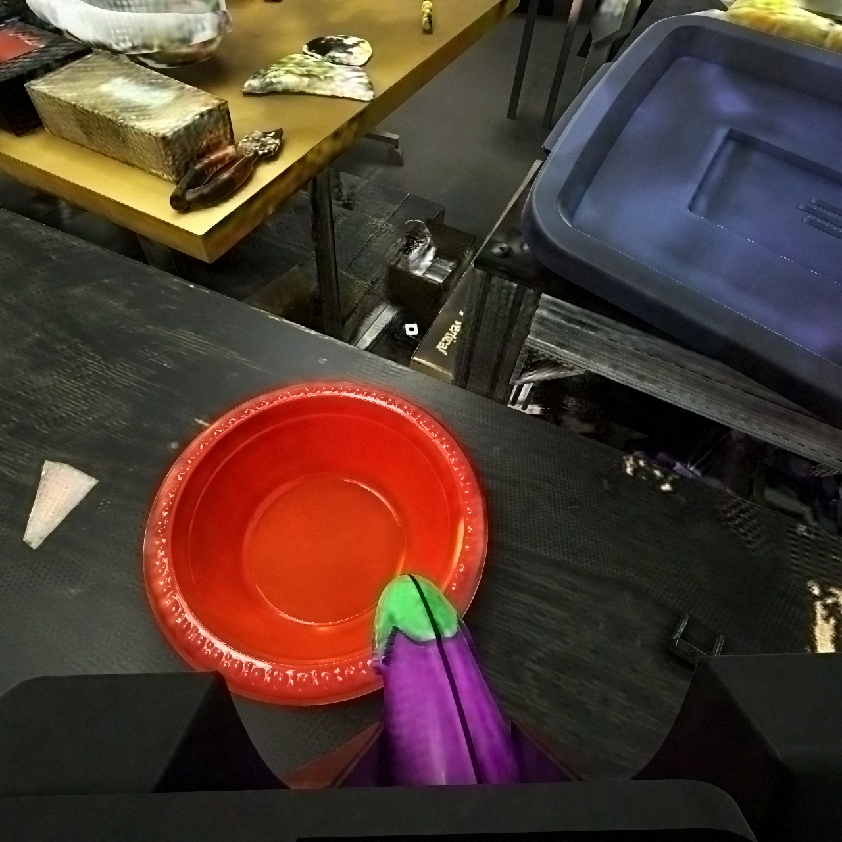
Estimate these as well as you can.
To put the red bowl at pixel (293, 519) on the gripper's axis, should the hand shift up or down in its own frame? down
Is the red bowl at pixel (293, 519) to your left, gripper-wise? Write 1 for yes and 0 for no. 1
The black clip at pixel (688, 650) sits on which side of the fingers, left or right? right
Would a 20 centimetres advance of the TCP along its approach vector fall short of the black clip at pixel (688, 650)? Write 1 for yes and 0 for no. 0
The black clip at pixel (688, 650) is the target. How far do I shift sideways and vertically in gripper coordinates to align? 13.9 centimetres right, then 8.6 centimetres down
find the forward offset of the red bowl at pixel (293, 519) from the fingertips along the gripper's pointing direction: 17.4 centimetres
